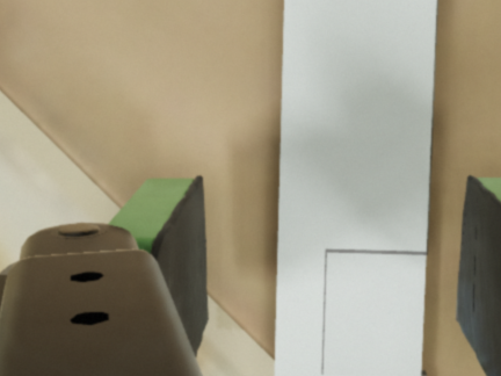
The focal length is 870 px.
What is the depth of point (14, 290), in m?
0.06
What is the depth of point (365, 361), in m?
0.15
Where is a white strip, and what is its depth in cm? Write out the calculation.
Position in the image: (383, 159)
Opposite edges: (280, 140), (432, 144)
Span in the image = √((432 - 280)² + (144 - 140)²) = 152 px
Actual span ≈ 2.5 cm
Distance = focal length × actual span / span in the image = 870 × 2.5 / 152 = 14.3 cm
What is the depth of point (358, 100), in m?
0.14
